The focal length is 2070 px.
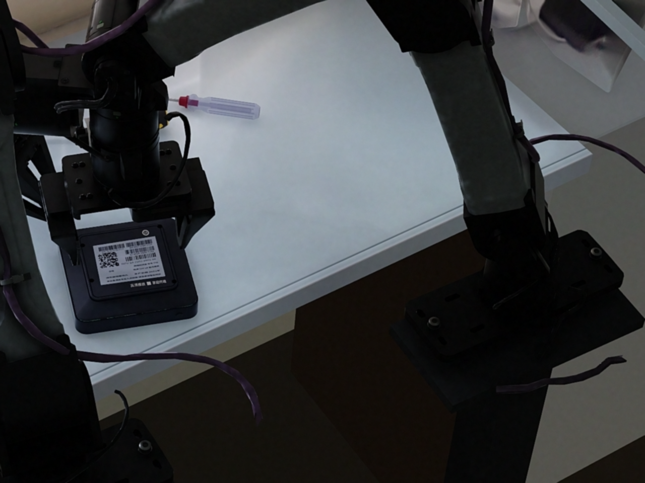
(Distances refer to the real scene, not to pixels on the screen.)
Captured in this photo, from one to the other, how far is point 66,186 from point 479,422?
18.29 inches

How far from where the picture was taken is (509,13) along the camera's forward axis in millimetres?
2212

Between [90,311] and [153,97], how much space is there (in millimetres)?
232

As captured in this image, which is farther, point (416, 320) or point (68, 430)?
point (416, 320)

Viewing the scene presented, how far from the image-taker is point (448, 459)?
6.690 ft

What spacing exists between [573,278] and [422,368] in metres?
0.163

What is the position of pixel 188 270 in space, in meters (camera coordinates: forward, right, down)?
(1.854, -0.120, 0.026)

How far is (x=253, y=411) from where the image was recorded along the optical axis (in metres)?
1.652

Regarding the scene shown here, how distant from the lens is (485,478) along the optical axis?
6.510 ft

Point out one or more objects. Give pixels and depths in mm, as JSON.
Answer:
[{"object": "clear handled screwdriver", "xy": [220, 109], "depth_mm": 2007}]

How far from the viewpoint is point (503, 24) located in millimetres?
2222

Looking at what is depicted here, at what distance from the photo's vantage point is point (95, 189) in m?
1.750

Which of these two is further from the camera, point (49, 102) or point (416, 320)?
point (416, 320)

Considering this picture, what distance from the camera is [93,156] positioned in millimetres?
1729

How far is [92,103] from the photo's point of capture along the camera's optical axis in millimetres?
1633

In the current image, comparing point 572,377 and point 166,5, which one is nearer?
point 166,5

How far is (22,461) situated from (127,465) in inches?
4.65

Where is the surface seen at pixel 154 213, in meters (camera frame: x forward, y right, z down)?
(1.758, -0.142, -0.024)
